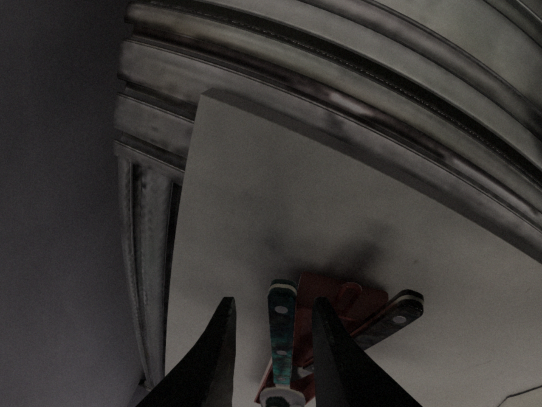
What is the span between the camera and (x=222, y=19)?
105 millimetres

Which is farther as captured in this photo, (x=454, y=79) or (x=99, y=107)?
(x=99, y=107)

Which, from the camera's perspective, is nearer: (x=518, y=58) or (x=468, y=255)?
(x=518, y=58)

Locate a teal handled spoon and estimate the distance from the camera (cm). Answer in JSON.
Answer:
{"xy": [278, 395], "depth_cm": 23.0}

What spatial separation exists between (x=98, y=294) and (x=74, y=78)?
0.727ft

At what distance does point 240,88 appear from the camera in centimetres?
11.6

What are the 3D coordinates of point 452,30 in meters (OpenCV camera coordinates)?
(0.060, -0.057, 0.070)

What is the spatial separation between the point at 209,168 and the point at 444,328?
17.4 centimetres

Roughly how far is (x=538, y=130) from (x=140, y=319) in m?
0.368

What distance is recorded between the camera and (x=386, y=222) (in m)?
0.121

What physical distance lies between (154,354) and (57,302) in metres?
0.207

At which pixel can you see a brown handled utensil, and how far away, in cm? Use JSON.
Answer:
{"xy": [379, 321], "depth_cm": 11.1}

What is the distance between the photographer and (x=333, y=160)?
11.1cm

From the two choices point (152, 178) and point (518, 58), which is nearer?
point (518, 58)

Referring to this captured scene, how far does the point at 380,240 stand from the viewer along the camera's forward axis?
5.01 inches

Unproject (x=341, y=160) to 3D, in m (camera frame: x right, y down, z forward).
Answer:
(0.027, -0.017, 0.110)

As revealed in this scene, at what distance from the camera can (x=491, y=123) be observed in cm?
8.3

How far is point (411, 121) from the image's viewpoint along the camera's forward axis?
0.105 metres

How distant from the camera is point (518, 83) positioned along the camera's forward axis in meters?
0.071
